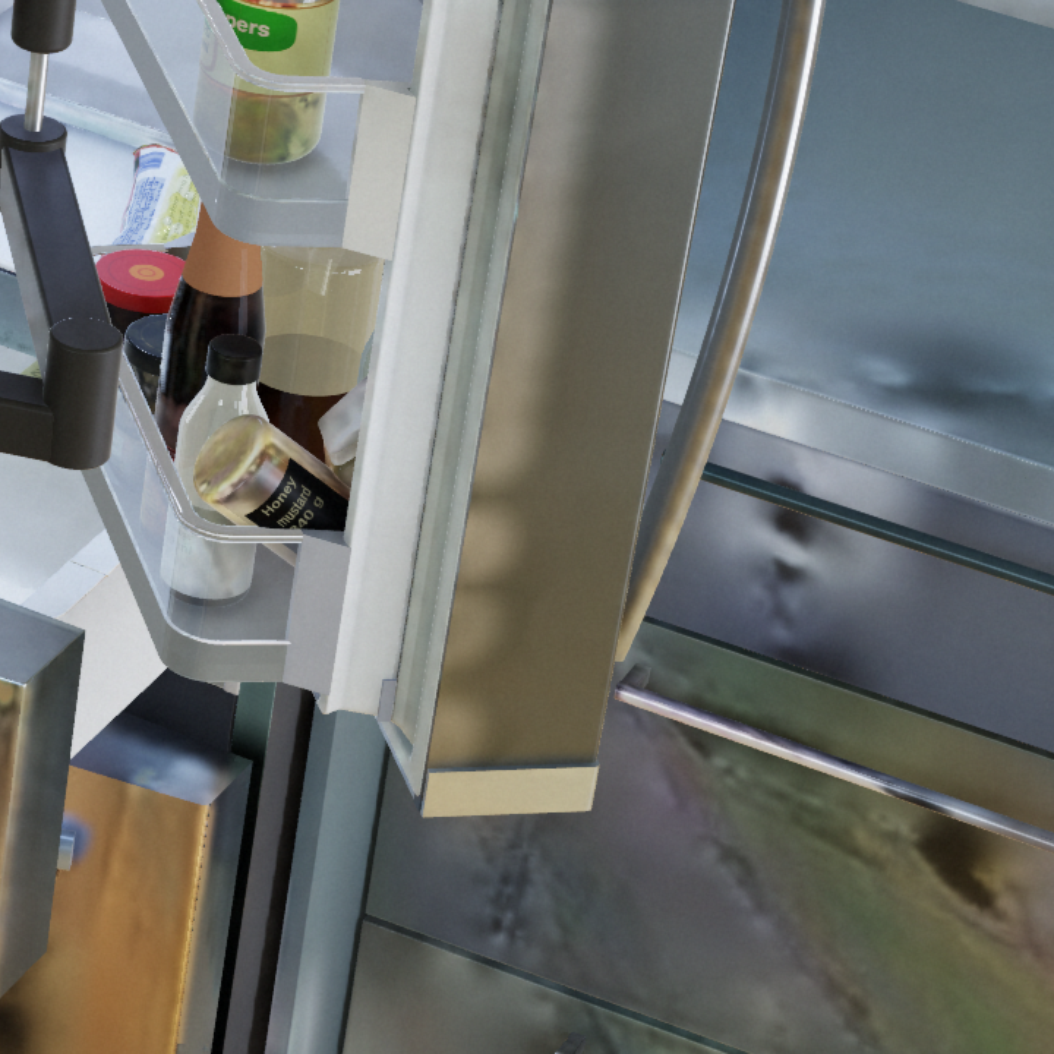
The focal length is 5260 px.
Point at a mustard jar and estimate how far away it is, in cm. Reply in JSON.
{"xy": [293, 498], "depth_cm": 290.2}
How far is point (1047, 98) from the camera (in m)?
3.77
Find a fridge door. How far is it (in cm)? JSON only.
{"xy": [504, 158], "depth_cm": 277.9}
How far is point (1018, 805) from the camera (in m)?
3.43
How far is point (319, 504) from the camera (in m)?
2.91
